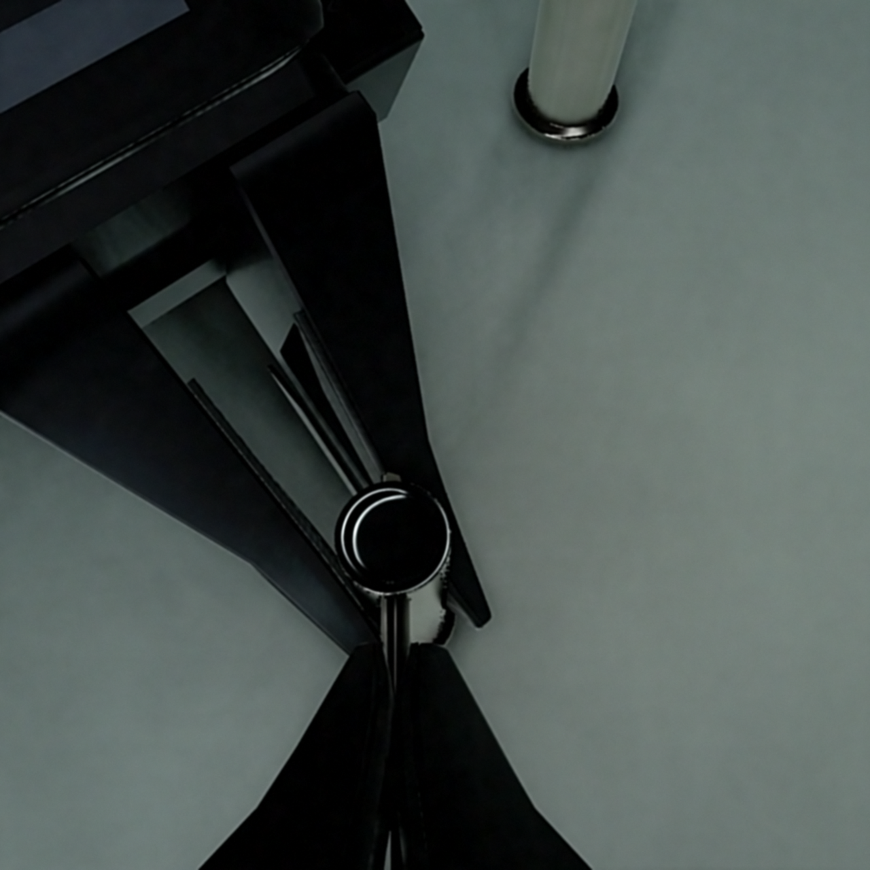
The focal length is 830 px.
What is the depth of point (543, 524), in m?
0.165
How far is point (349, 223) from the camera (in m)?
0.108
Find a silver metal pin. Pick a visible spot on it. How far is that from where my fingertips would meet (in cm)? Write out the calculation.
Where the fingertips would meet: at (393, 692), depth ≈ 9.6 cm
Silver metal pin: at (586, 103), depth ≈ 18.9 cm
Ahead = object depth - fingertip depth = 18.9 - 9.6 = 9.3 cm
Right of the fingertips ≈ 3.9 cm
Down from the fingertips ≈ -10.5 cm
Straight-line distance = √(ahead² + right² + down²) = √(9.3² + 3.9² + (-10.5)²) = 14.6 cm
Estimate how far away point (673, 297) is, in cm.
18.4
